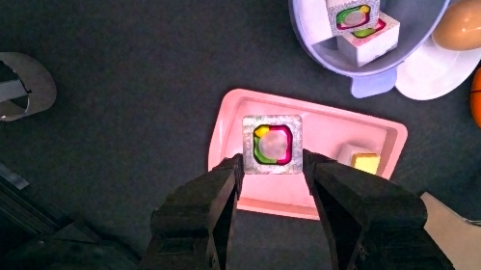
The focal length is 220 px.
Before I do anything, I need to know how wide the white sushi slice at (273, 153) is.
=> 3.7 cm
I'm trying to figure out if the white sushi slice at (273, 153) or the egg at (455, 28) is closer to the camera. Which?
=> The white sushi slice
